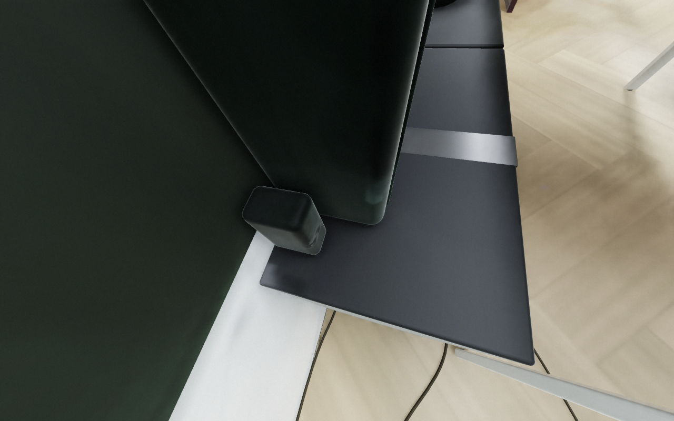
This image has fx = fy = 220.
Measure the straight-line distance from the spot at [589, 166] to the black case at [284, 226]. Use a full sentence. -> The distance from the spot at [589, 166] to the black case at [284, 226] is 46 inches.
What's the depth to the black case at [284, 226]? Use a full sentence. -> Measured from the camera, the black case at [284, 226] is 7 inches away.
Tell me how far into the scene the spot at [672, 88] sits, measured from the camera. Use a full sentence. -> From the viewpoint of this photo, the spot at [672, 88] is 36 inches away.
Say whether the spot at [218, 287] sits closer to the lens than the spot at [34, 146] does. Return a boolean. -> false
